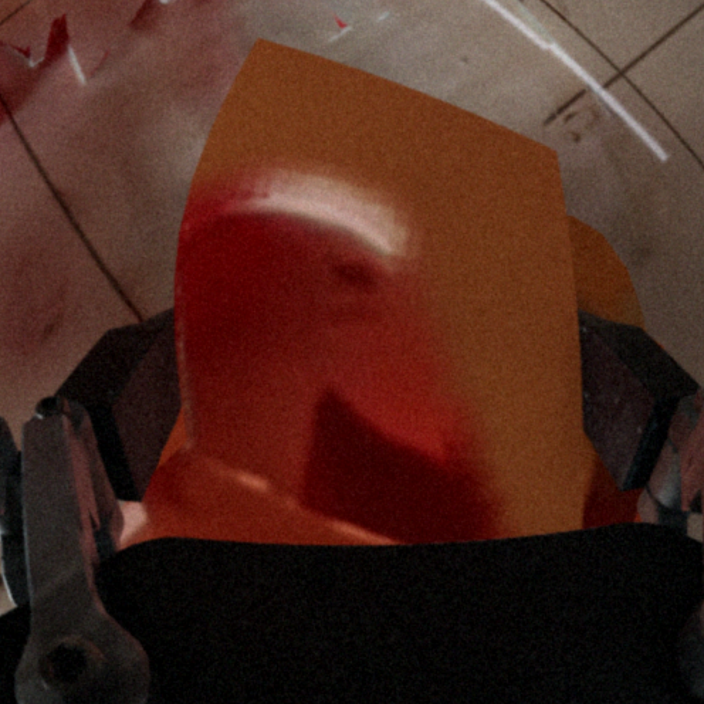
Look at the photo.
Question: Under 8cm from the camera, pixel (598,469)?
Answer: Nope.

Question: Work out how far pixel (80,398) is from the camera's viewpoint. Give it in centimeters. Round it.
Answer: 7cm.

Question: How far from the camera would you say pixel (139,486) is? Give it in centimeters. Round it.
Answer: 8cm.

